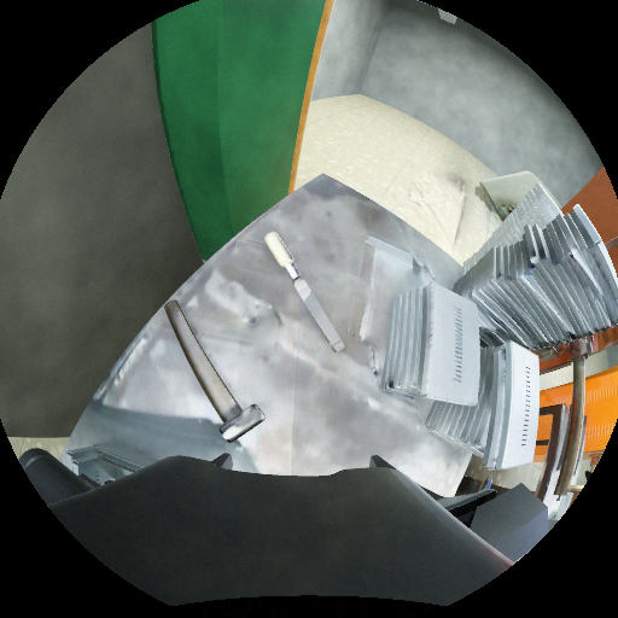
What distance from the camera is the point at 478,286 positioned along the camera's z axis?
0.33 metres

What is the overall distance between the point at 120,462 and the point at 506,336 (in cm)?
69.6

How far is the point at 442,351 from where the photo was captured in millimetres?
260

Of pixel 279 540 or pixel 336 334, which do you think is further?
pixel 336 334

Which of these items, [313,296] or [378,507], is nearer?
[378,507]

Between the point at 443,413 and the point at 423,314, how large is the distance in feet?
0.56

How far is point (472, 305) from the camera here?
305mm

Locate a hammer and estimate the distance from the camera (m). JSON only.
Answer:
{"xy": [246, 421], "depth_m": 0.256}

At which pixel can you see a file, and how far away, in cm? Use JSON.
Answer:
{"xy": [278, 244], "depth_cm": 37.7}

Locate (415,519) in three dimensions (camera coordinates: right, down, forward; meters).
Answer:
(0.010, 0.020, 0.013)

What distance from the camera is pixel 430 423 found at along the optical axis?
0.31 metres

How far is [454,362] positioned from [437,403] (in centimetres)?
12.7

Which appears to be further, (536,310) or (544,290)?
(536,310)

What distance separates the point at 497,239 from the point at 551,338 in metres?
0.25

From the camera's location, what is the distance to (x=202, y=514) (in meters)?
0.01

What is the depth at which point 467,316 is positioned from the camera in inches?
11.56

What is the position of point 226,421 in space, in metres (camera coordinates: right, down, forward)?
(-0.108, 0.148, 0.257)

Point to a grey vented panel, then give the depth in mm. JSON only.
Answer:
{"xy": [518, 454], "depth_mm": 157}

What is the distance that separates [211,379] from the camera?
0.900ft

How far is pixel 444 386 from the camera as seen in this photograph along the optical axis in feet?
0.79
